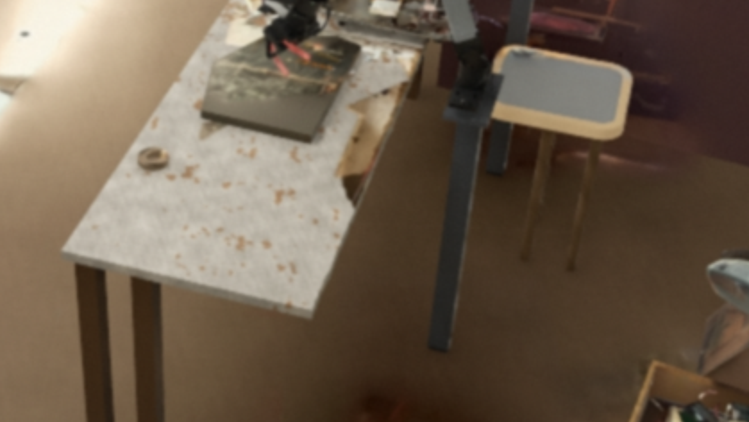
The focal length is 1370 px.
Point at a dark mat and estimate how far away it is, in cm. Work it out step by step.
Pixel: (235, 92)
Endpoints: (212, 64), (337, 93)
Apparent span = sqrt((337 - 212)**2 + (93 - 64)**2) = 128 px
Real span ~ 30.7 cm
Distance = focal length * real span / apparent span = 1370 * 30.7 / 128 = 328.6 cm
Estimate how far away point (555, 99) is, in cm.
366.8
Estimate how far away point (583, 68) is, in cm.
379.3
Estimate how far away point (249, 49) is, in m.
3.266
